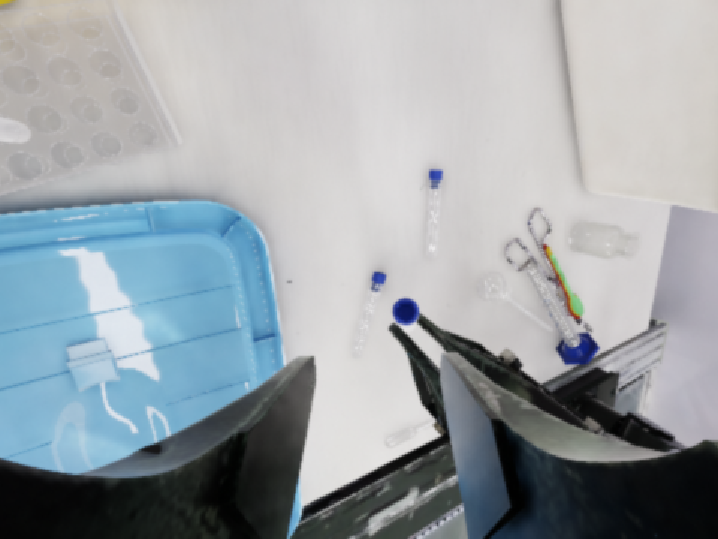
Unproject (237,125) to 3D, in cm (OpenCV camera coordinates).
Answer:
(-8.6, -10.4, 28.1)

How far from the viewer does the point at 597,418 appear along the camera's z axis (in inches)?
19.82

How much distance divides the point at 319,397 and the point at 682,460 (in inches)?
14.28

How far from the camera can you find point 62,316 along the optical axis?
0.26 metres

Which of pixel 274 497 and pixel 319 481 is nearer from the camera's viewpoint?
pixel 274 497

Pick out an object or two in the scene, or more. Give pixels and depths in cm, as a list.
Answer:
- glass thistle funnel (491,292): 43.5 cm
- small clear glass flask (605,240): 43.3 cm
- clear tray (53,63): 22.9 cm
- clear measuring cylinder (584,345): 49.4 cm

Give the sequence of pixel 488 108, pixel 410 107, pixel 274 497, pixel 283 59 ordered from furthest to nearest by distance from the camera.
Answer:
pixel 488 108
pixel 410 107
pixel 283 59
pixel 274 497

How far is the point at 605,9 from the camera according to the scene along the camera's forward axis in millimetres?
337

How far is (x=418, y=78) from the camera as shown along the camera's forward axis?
331 millimetres

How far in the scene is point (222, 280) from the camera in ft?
0.95

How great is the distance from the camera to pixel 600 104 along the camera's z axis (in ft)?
1.26

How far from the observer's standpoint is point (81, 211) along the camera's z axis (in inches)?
9.82

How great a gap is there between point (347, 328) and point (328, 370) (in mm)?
45

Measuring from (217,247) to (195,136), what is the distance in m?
0.08

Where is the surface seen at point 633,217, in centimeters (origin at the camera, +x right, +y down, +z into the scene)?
(42.3, -7.9, 53.9)

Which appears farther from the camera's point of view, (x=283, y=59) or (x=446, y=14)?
(x=446, y=14)

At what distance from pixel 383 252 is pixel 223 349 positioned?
0.527 ft

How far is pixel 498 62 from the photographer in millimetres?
363
